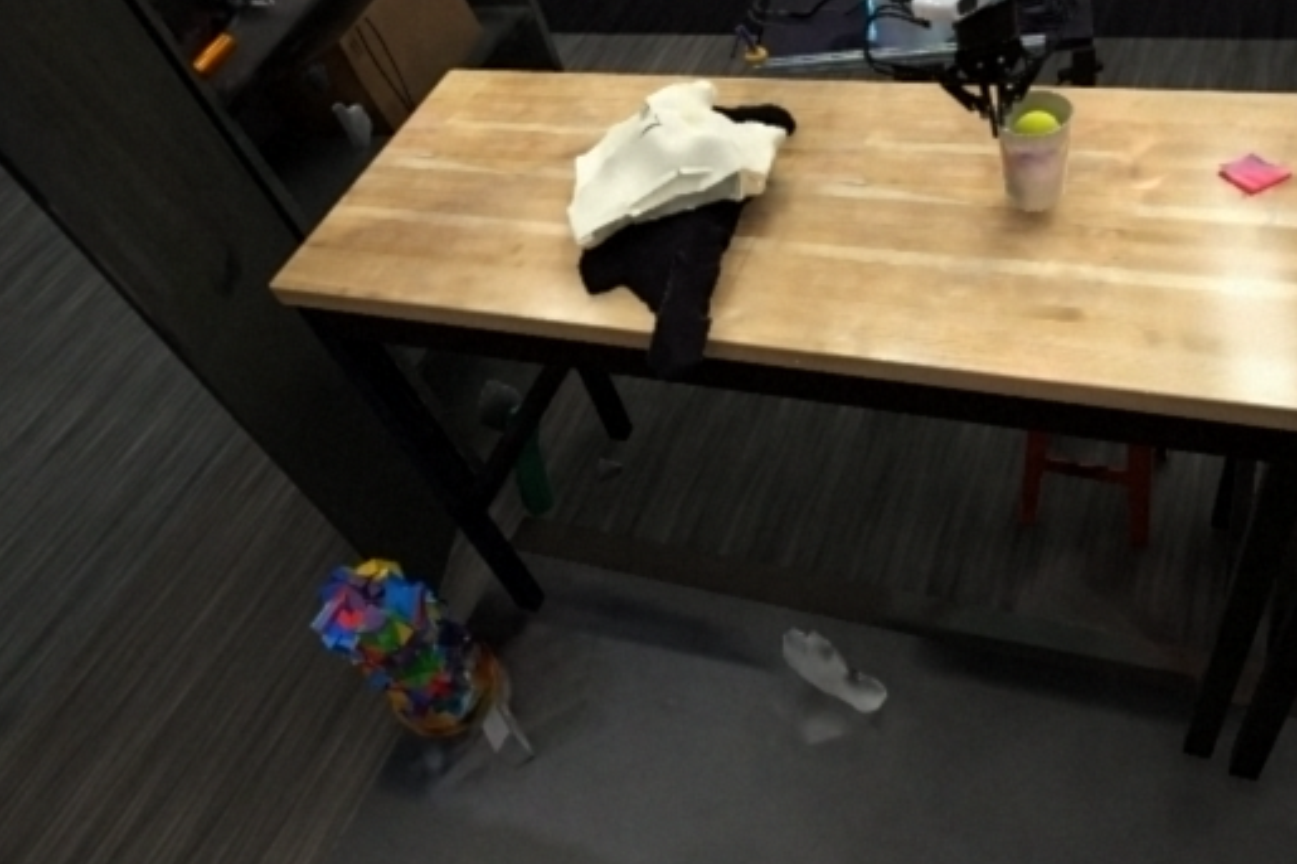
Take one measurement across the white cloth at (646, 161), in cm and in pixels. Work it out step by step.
Real size: about 30.6 cm
Opposite edges: (574, 184), (762, 125)
Apparent size = sqrt((762 - 574)^2 + (184 - 125)^2) = 197 px
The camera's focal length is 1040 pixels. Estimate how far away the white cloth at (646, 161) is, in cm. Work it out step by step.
Depth = focal length * real size / apparent size = 1040 * 30.6 / 197 = 161.5 cm
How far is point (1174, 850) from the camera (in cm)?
186.0
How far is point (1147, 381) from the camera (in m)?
1.23
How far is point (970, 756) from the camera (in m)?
2.04
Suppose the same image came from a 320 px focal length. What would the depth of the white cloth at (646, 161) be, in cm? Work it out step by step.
Depth = focal length * real size / apparent size = 320 * 30.6 / 197 = 49.7 cm
